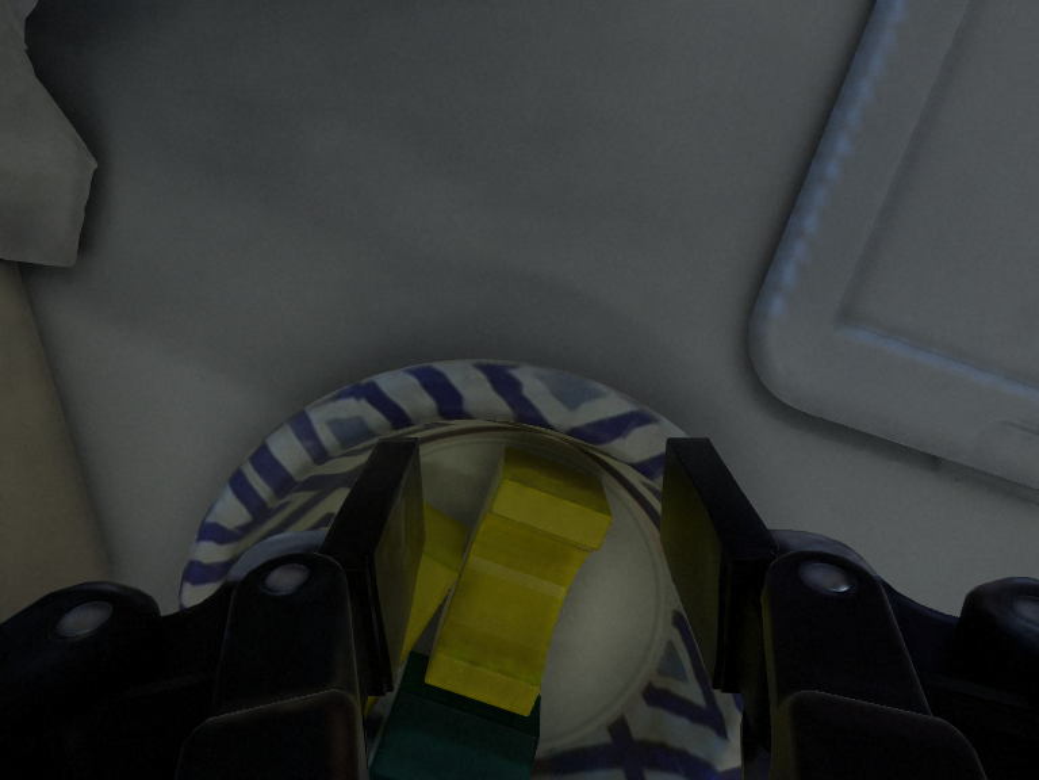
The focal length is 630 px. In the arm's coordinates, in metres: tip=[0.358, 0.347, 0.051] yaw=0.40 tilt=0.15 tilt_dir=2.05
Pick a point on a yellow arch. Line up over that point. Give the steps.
Yellow arch: at (535, 522)
Where the gripper would land: (538, 427)
Gap right in the picture ≈ -0.001 m
Gap up in the picture ≈ -0.022 m
Picture right, in the arm's axes = (cos(yaw), sin(yaw)) = (cos(0.40), sin(0.40)) = (0.921, 0.389)
Picture up, in the arm's axes = (-sin(yaw), cos(yaw)) = (-0.389, 0.921)
Move = gap right * picture right + gap up * picture up = -0.001 * (0.921, 0.389) + (-0.022) * (-0.389, 0.921) = (0.008, -0.021) m
Goal = tip + move = (0.358, 0.347) + (0.008, -0.021) = (0.366, 0.326) m
Length of the move = sqrt(0.008^2 + (-0.021)^2) = 0.022 m
Already lined up (within 0.02 m)? 0.022 >= 0.02, so no
